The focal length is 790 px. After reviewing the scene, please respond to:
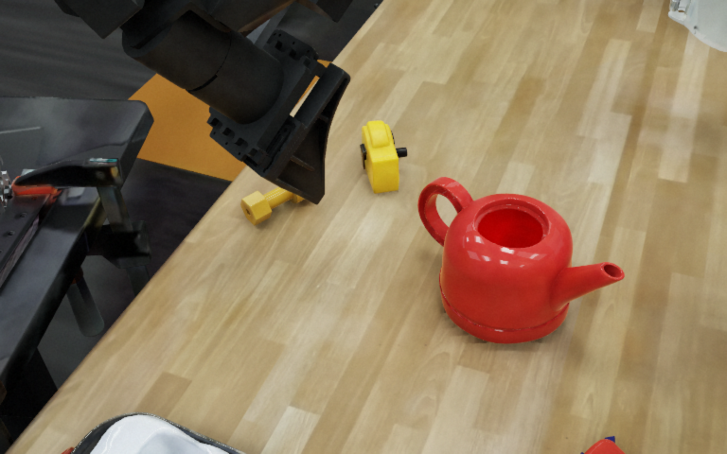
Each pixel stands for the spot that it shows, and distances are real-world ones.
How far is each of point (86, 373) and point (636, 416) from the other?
1.393 ft

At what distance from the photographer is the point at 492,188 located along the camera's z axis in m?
0.782

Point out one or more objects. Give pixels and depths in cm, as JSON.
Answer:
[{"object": "red teapot", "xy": [500, 278], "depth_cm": 59.4}, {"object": "yellow toy dumbbell", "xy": [257, 203], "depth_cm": 74.1}, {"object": "yellow toy tape measure", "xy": [373, 147], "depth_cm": 76.9}]

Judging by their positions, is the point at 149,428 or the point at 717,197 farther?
the point at 717,197

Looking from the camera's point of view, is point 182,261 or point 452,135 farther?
point 452,135

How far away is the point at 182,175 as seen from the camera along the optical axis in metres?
1.999

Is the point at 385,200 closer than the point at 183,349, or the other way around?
the point at 183,349

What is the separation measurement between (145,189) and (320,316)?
1401 mm

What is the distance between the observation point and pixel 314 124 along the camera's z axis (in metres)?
0.617

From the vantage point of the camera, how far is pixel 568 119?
0.864 metres

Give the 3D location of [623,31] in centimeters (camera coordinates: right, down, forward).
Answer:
(32.9, -24.7, 100.2)

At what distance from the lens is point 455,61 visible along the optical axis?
96.4cm

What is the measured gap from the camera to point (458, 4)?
1.075 m

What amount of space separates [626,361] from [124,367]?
15.62 inches

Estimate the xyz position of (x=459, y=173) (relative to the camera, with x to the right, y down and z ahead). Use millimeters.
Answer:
(97, -54, 802)

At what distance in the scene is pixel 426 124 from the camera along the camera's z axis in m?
0.868

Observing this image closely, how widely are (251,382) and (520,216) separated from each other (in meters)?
0.263

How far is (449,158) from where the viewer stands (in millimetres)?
821
